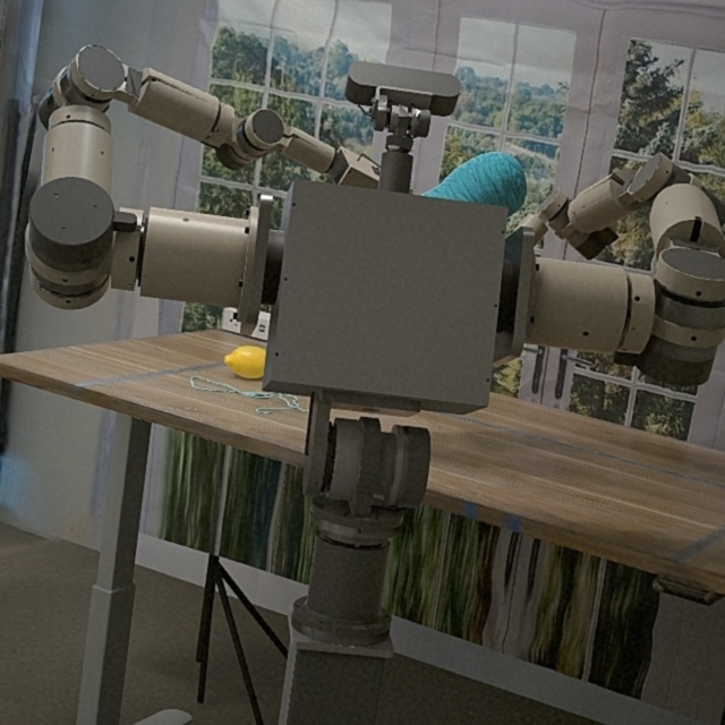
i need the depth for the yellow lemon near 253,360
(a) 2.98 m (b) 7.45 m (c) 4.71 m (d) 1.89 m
(a) 2.98 m
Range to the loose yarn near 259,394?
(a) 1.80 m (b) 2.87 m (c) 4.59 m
(b) 2.87 m
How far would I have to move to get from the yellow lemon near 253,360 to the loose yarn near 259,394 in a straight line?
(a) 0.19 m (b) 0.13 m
(b) 0.13 m
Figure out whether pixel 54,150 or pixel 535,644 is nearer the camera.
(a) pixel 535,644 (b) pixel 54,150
(b) pixel 54,150
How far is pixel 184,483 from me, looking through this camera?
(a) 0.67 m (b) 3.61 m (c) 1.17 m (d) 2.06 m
(b) 3.61 m
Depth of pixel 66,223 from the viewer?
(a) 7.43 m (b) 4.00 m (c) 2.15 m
(c) 2.15 m
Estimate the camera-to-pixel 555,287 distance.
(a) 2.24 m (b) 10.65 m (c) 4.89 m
(a) 2.24 m
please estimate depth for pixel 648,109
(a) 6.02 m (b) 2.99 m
(b) 2.99 m
